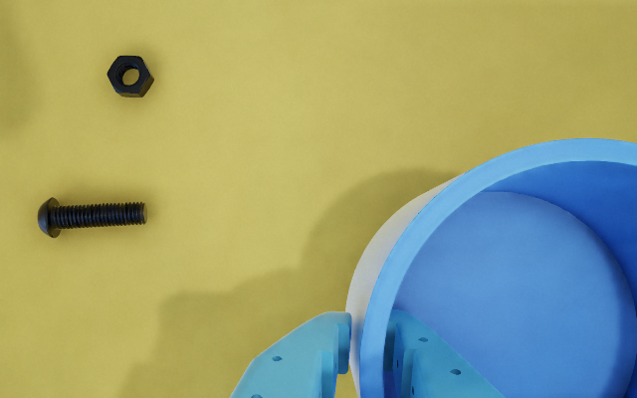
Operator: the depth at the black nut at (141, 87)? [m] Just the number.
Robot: 0.19
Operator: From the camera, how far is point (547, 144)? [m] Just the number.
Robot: 0.10
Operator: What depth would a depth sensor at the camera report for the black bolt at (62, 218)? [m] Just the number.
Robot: 0.18
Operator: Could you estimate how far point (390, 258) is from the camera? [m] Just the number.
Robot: 0.09
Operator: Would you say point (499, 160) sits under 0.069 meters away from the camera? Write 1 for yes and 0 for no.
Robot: 0
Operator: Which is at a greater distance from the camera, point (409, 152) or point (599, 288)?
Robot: point (409, 152)
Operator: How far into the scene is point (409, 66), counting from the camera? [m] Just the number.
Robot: 0.20
